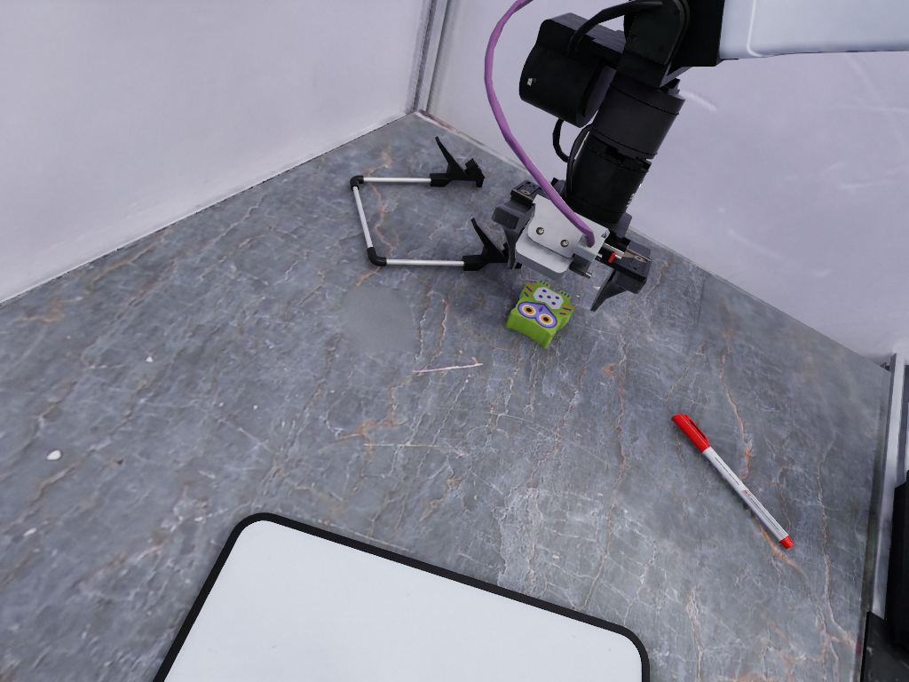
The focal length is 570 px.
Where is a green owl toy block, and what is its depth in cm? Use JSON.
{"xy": [534, 312], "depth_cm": 58.1}
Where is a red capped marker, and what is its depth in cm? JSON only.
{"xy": [696, 437], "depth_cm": 53.4}
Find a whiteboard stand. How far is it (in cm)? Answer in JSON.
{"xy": [438, 181], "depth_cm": 72.2}
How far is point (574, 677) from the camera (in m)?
0.378
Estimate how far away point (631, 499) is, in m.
0.484
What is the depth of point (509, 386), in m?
0.537
